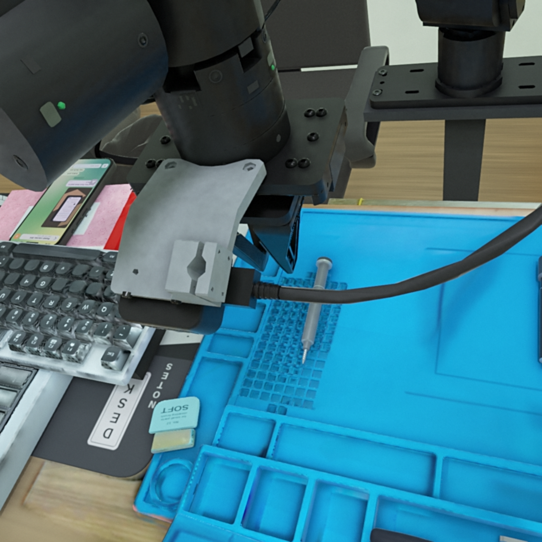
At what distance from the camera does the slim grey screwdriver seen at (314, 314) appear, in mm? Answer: 407 millimeters
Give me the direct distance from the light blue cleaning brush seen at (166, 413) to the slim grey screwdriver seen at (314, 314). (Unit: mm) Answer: 138 millimeters
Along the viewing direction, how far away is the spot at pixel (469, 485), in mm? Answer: 311 millimeters
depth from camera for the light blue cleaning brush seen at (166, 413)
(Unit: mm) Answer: 383 millimeters
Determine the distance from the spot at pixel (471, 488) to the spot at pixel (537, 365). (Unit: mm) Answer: 100 millimeters
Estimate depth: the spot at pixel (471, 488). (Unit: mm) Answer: 310 millimeters
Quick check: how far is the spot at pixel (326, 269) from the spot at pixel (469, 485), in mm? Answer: 197 millimeters
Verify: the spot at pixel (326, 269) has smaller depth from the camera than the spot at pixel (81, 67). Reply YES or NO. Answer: NO
